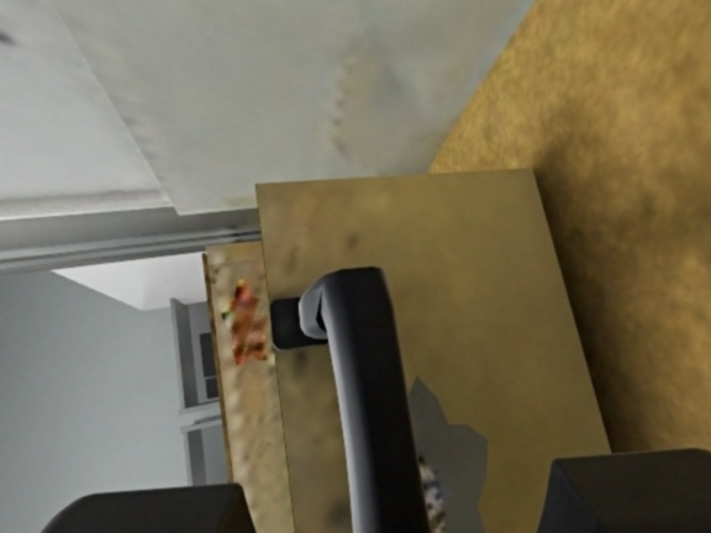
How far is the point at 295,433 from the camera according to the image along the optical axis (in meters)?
0.191

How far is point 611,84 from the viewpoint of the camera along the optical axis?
196 mm

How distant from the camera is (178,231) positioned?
436mm

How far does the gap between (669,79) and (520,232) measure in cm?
9.9

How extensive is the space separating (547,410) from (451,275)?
8.7 cm

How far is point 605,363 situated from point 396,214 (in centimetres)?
14.4

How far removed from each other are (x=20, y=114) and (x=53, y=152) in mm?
48

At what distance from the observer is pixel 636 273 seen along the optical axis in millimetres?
196

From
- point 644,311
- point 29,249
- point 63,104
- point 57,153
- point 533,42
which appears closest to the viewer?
point 644,311

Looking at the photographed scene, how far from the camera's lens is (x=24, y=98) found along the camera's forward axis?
0.270 meters

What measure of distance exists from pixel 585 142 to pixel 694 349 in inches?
4.54

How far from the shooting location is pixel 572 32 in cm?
21.6

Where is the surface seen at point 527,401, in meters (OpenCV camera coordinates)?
(0.091, 0.071, 0.212)

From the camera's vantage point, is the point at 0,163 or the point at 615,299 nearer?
the point at 615,299

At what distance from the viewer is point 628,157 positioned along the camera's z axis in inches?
7.54

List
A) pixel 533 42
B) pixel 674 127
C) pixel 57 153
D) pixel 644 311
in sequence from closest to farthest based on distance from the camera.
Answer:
pixel 674 127 < pixel 644 311 < pixel 533 42 < pixel 57 153

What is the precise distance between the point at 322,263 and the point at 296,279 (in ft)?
0.051

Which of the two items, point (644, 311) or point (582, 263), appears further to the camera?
point (582, 263)

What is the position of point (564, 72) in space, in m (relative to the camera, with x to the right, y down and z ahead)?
(0.117, -0.109, 0.225)

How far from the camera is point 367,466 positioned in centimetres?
11.3

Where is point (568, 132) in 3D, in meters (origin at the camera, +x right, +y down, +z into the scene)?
(0.121, -0.076, 0.228)

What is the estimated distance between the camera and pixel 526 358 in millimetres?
218

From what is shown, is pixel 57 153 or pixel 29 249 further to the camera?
pixel 29 249
